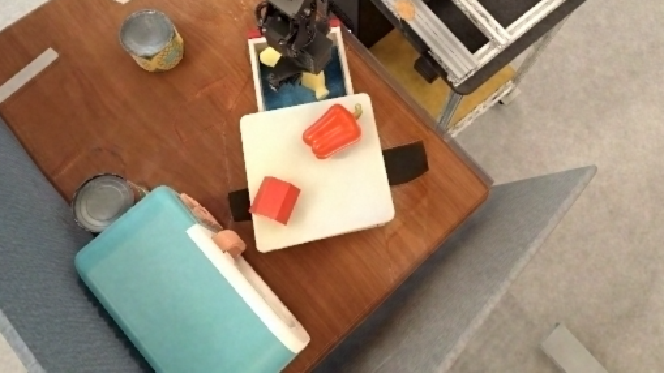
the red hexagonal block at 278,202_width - 4.0 centimeters
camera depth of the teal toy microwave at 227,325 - 52.5 centimeters
